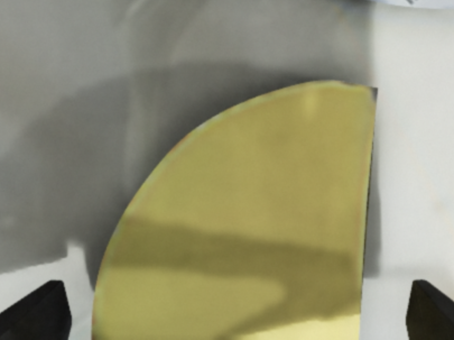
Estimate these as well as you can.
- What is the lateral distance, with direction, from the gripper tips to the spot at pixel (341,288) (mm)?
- Estimate: 26mm to the right.
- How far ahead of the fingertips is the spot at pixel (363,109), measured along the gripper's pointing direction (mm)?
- Around 17mm forward.
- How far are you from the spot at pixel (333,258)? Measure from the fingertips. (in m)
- Estimated at 0.025m.
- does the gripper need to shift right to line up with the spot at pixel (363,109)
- Yes
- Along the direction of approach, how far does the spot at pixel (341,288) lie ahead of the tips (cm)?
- 0.7cm from the fingertips.
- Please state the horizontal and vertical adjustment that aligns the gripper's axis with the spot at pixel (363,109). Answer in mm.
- You'd move 29mm to the right and 42mm up.
